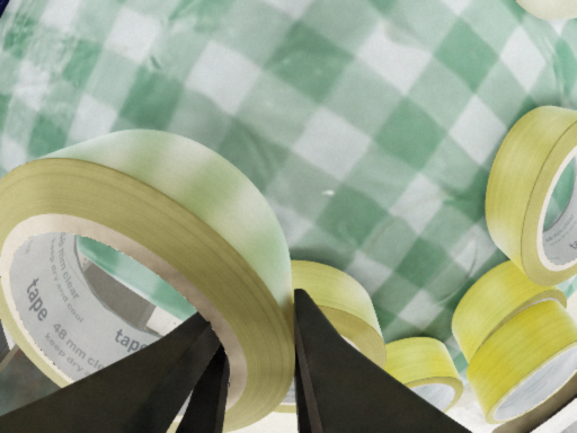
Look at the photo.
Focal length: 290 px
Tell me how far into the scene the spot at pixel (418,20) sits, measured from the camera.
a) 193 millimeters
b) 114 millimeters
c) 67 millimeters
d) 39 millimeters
b)
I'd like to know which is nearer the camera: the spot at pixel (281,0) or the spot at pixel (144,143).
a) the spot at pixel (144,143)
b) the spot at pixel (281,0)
a)
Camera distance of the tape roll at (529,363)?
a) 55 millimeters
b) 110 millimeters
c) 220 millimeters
b)
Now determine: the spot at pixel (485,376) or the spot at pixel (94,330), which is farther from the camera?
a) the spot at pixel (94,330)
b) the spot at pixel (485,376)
b)
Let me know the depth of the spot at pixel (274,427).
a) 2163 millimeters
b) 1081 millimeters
b)
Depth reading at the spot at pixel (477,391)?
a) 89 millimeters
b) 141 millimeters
b)
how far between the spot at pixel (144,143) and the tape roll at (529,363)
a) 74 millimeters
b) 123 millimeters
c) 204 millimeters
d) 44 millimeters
c)
